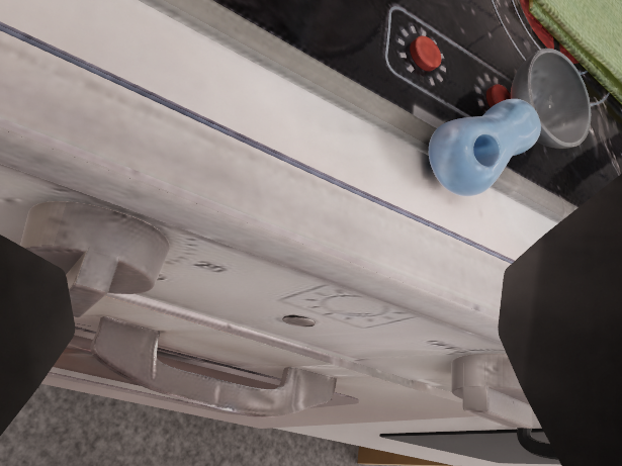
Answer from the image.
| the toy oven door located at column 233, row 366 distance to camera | 13.3 inches |
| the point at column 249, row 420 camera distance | 21.7 inches |
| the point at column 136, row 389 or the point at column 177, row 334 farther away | the point at column 136, row 389 |
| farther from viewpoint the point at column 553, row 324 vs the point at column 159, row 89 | the point at column 159, row 89 |
